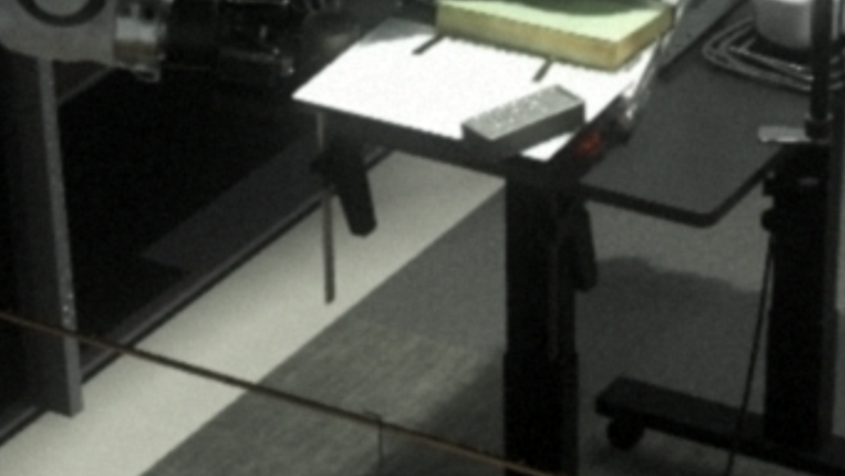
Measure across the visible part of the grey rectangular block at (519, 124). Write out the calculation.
Physical span ≈ 13.6 cm
Opposite edges: (461, 148), (584, 99)
Apparent span = sqrt((584 - 461)^2 + (148 - 99)^2) = 132 px
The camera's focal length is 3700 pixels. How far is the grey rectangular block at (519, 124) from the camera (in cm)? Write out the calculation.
Distance from the camera = focal length * physical span / apparent span = 3700 * 13.6 / 132 = 381.2 cm
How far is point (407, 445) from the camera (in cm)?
513.4
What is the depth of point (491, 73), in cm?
384.4
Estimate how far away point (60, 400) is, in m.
5.19
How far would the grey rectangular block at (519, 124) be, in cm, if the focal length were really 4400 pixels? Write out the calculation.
Distance from the camera = focal length * physical span / apparent span = 4400 * 13.6 / 132 = 453.3 cm
